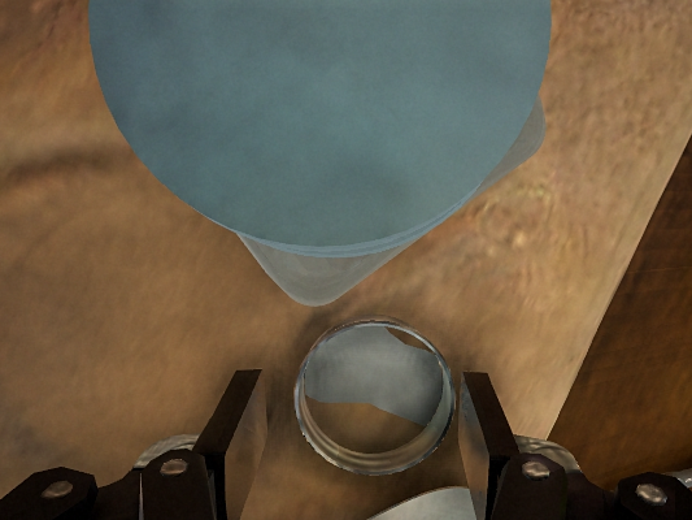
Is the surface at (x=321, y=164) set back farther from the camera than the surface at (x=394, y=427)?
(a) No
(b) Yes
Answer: (a) No
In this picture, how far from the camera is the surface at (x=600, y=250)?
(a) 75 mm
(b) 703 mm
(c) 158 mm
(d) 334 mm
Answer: (c) 158 mm
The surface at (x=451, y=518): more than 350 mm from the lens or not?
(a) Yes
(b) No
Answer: (b) No
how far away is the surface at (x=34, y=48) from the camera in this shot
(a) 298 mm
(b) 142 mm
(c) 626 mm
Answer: (b) 142 mm
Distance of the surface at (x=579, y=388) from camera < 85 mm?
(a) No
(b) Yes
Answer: (a) No
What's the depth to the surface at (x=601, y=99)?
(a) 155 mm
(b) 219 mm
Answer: (a) 155 mm
